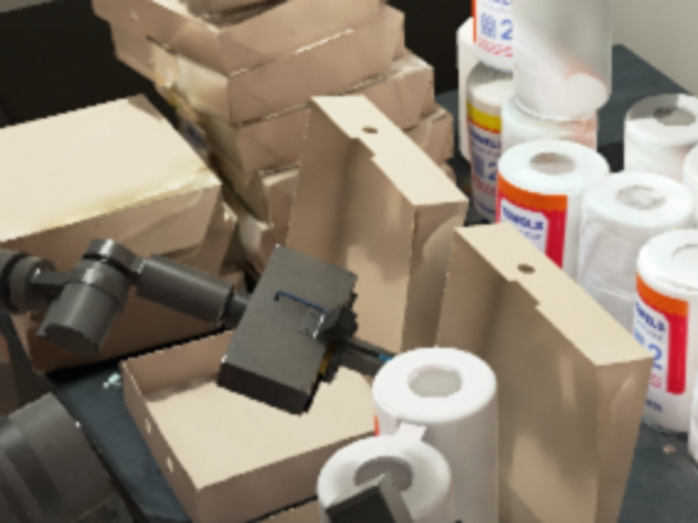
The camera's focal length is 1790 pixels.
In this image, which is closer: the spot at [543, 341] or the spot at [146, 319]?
the spot at [543, 341]

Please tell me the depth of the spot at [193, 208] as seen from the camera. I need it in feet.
~6.4 feet

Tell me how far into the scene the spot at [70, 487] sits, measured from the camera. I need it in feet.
~3.5 feet

